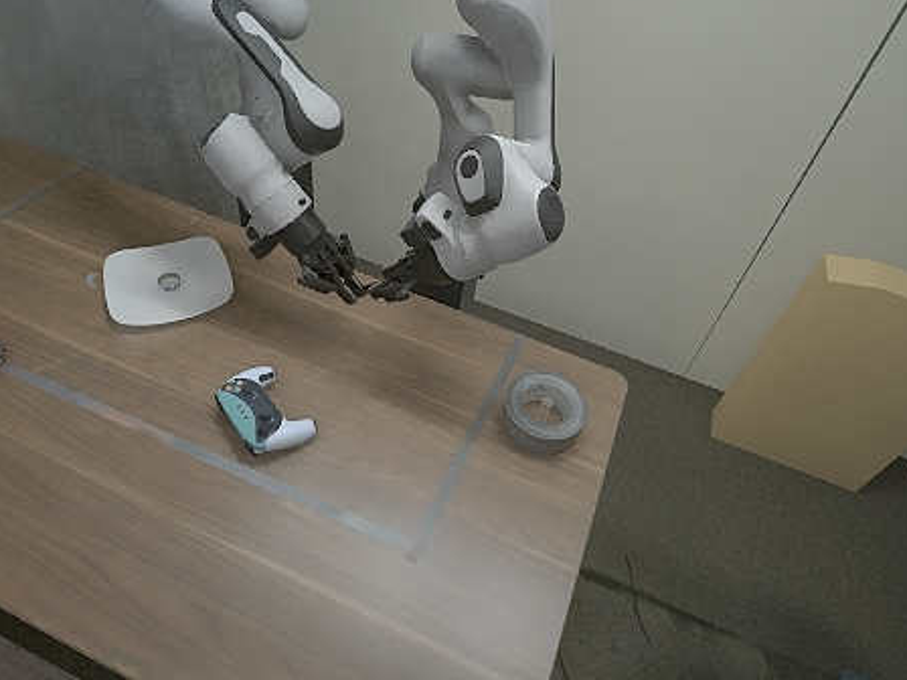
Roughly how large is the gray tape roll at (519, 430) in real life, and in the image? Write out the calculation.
Actual size ≈ 13.6 cm
Edges: (504, 393), (580, 431)
Apparent size = √((580 - 504)² + (431 - 393)²) = 85 px
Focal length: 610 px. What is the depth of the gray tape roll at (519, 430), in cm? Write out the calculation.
Depth = focal length × actual size / apparent size = 610 × 13.6 / 85 = 97.6 cm
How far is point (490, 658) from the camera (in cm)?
76.6
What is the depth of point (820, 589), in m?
1.792
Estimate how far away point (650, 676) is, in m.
1.565
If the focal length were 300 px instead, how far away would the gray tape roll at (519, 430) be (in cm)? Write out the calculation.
Depth = focal length × actual size / apparent size = 300 × 13.6 / 85 = 48.0 cm
